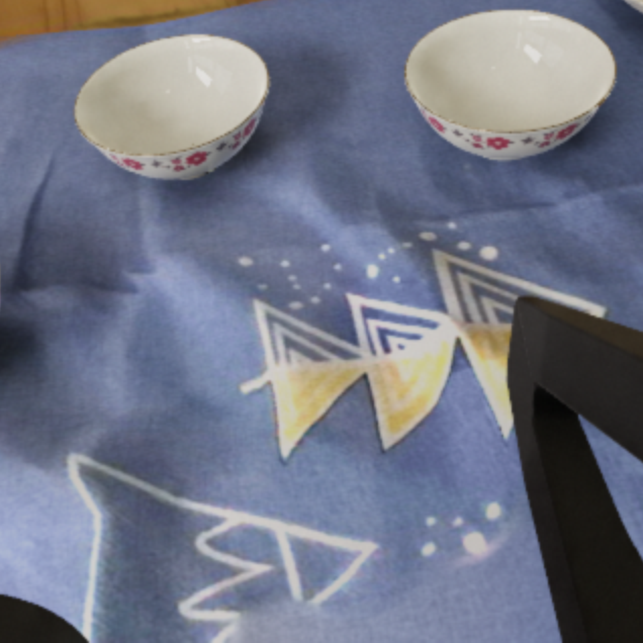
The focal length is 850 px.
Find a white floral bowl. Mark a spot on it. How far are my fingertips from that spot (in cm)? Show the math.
Where the fingertips would meet: pixel (206, 345), depth ≈ 12.5 cm
White floral bowl: pixel (530, 57), depth ≈ 40.9 cm
Ahead = object depth - fingertip depth = 40.9 - 12.5 = 28.4 cm
Right of the fingertips ≈ 11.9 cm
Down from the fingertips ≈ -11.6 cm
Straight-line distance = sqrt(ahead^2 + right^2 + down^2) = sqrt(28.4^2 + 11.9^2 + (-11.6)^2) = 32.9 cm
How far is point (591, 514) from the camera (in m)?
0.103
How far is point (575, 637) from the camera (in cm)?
9.8
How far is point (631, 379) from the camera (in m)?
0.080
